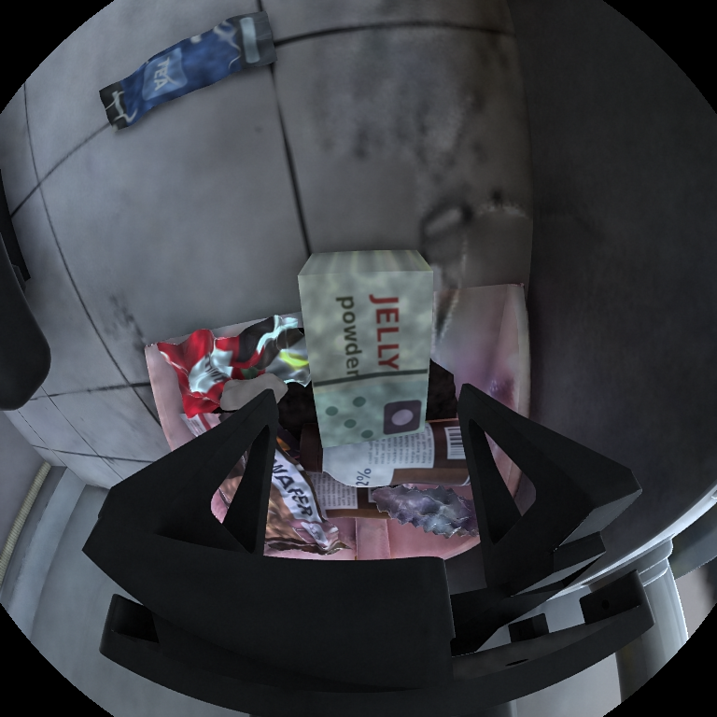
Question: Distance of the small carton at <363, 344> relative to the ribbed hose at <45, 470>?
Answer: 29.3 inches

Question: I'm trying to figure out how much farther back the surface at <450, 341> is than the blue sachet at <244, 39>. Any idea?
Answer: 4.5 inches

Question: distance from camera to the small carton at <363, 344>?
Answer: 5.7 inches

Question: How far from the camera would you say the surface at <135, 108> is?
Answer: 3.6 inches

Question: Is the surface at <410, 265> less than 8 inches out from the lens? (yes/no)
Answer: Yes

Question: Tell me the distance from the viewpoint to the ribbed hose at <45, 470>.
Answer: 13.8 inches

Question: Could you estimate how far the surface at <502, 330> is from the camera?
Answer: 7.2 inches

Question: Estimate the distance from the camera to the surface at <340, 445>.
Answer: 7.6 inches

